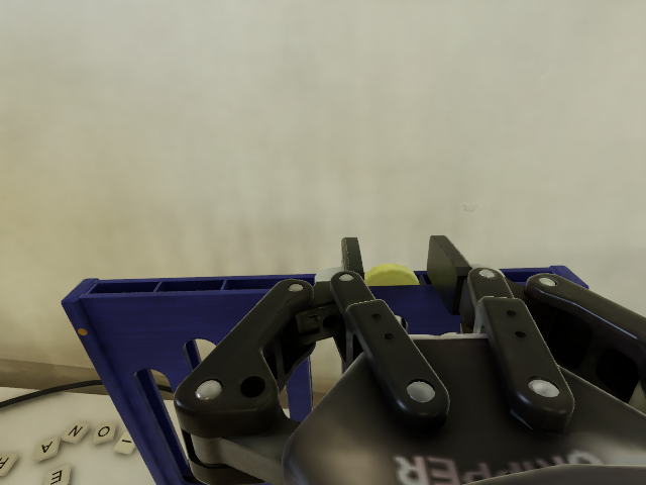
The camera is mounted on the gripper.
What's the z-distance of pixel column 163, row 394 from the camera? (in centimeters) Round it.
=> 51
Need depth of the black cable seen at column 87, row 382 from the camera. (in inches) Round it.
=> 16
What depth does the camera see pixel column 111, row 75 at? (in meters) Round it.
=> 0.29
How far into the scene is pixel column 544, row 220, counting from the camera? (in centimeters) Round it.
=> 30
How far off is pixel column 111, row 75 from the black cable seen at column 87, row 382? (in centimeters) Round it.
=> 36
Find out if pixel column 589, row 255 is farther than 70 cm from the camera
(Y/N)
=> N
